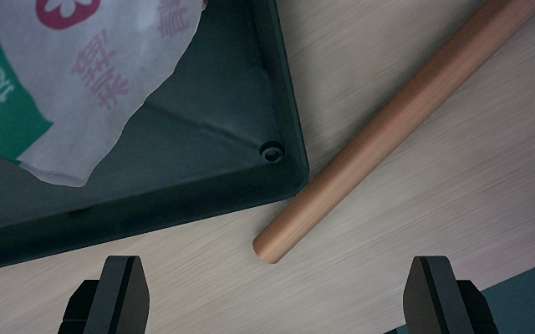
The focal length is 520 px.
<question>Say how far the tool tip is from the spot at 22,137. Report lengths in cm.</question>
<answer>7.1 cm</answer>
<question>Quick one: lateral offset from the jaws to the brown rolling pin at pixel 458,66 (cm)?</question>
<answer>right by 9.8 cm</answer>
<question>Is the spot at 375,268 inside 39 cm of the manipulator's finger tips? (Y/N)</question>
<answer>Y</answer>
<question>Side of the spot at 454,118 with respect to the end effector: left or right?</question>
<answer>right</answer>
<question>What distance along the pointing axis separates the jaws from the brown rolling pin at pixel 458,66 (cm)?</question>
<answer>16.1 cm</answer>
<question>Checking: how far is the spot at 454,118 from my camera right now (cm)?</question>
<answer>32.5 cm</answer>
